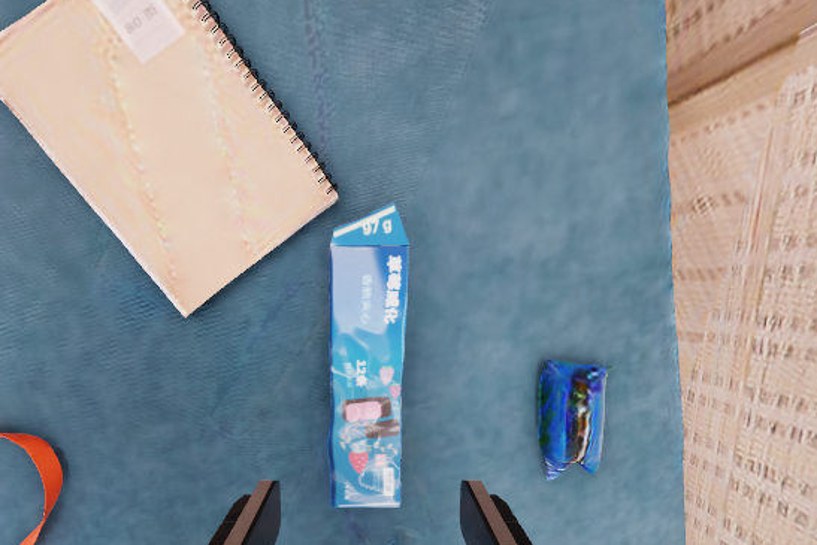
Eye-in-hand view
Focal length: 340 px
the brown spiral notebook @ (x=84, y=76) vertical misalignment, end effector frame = 9in up
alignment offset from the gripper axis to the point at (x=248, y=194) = 4in to the left and 6in up
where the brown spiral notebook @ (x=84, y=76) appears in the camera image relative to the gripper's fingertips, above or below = above
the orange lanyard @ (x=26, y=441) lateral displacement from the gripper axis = 10in to the left
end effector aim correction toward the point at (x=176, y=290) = 6in to the left and 3in up
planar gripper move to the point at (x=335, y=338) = 1in to the left and 2in up
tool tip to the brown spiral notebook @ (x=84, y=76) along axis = 5in
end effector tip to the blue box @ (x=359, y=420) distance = 4in
